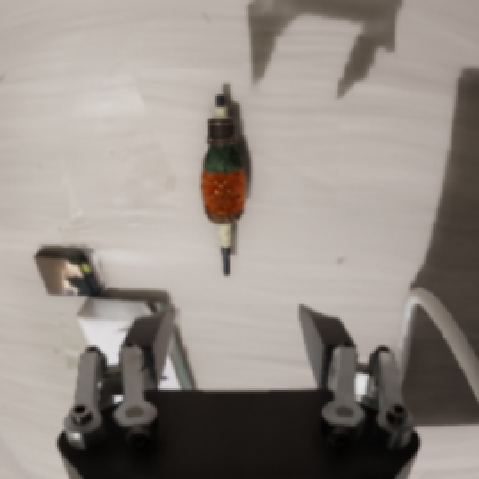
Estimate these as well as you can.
How far away does the black box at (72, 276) sit from the point where this was shot? Answer: 39.3 cm
How much left-right adjustment before the fingers are lined up with the black box? Answer: 18.2 cm to the left
In the end effector's frame, what is the left/right and up/down move toward the surface at (235, 211)? Answer: 0.0 cm to the left / 3.3 cm up
What distance along the pointing axis separates the jaws from the copper-wrapped spindle? Answer: 12.6 cm
Looking at the gripper, is the surface at (111, 335) off to its left or its right? Answer: left
Which way and how far, horizontally and vertically, to line the fingers up with the copper-wrapped spindle? Answer: 0.6 cm to the left / 5.3 cm up
Distance from the jaw tips to the surface at (235, 211) along the approach axis? Answer: 13.5 cm
how far do I still have to push forward to be even with the surface at (111, 335) Answer: 18.2 cm
